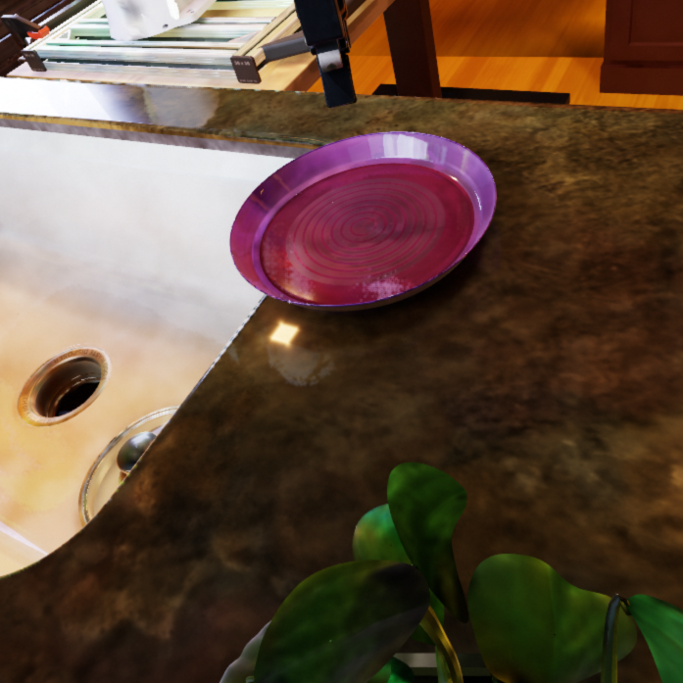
### Is the sink drain at (45, 405) nearer to the camera than the purple plate at (365, 222), or the other way round?
the purple plate

### The surface at (399, 81) vs the surface at (609, 618), which is nearer the lens?
the surface at (609, 618)

### distance from camera to the surface at (179, 474)? A rough figure will do.
0.36 meters

### How long would a straight line from the sink drain at (45, 405) to the surface at (107, 144) be? A rough figure will do.
0.32 meters

### Which is nearer to us in this shot, the surface at (107, 144) or the surface at (441, 341)?
the surface at (441, 341)

### How far back from the lens is the surface at (418, 71)? A rough figure will do.
1.80 meters

### what is distance of the surface at (408, 503) to the camera
A rough figure will do.
0.16 meters

